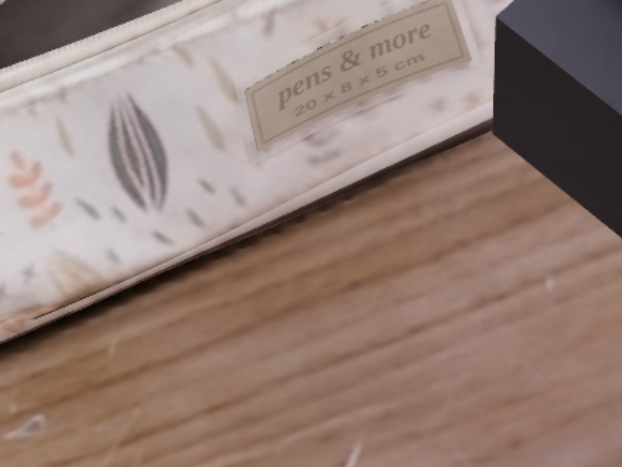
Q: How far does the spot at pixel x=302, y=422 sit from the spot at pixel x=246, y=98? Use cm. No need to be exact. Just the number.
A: 7
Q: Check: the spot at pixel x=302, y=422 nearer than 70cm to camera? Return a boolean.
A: true
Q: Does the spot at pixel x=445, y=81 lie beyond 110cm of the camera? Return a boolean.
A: false
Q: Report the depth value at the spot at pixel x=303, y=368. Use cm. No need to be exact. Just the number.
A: 49
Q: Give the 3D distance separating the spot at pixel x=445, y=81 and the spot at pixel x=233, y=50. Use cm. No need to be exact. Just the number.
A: 5
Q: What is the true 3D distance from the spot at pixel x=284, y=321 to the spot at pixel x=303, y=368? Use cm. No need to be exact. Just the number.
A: 1
